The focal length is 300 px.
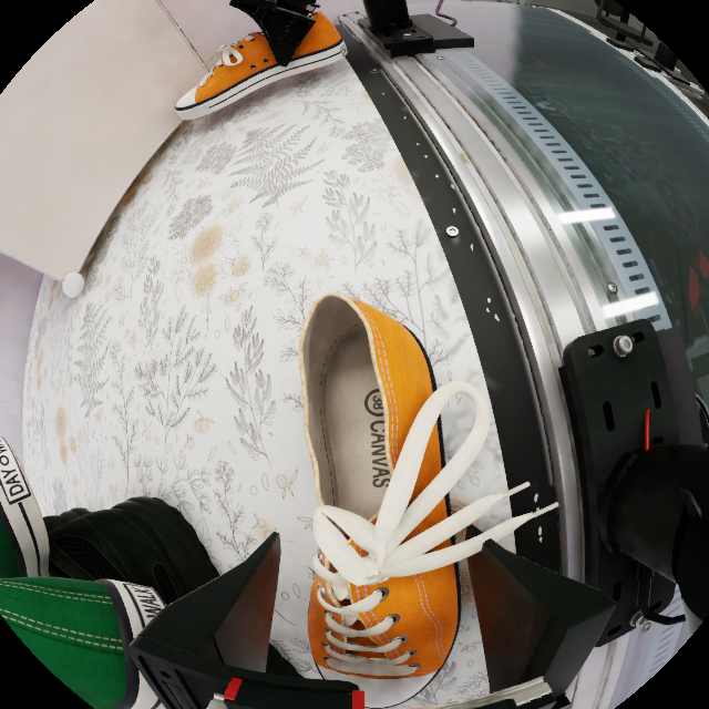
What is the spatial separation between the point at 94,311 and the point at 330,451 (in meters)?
0.346

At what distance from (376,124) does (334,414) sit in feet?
0.869

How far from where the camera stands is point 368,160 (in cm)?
22.1

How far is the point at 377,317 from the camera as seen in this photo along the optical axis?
0.115 meters

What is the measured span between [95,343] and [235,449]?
0.241 metres

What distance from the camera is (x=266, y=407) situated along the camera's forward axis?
7.45 inches

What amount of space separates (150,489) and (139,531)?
0.064 m

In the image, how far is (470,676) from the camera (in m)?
0.111

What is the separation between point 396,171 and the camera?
0.692ft

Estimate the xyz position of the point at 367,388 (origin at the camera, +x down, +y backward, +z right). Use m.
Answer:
(0.018, -0.161, 0.007)

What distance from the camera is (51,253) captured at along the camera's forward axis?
9.23 inches

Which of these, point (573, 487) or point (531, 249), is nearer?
point (573, 487)

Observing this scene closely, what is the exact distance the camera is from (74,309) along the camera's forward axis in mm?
296

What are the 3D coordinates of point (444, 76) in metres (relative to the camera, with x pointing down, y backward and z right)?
(-0.321, -0.234, 0.104)

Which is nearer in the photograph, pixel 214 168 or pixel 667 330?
pixel 667 330

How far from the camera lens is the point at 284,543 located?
6.50 inches

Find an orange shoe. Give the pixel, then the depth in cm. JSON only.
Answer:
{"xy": [370, 504], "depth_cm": 14.6}

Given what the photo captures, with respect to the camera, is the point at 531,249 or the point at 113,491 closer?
the point at 531,249
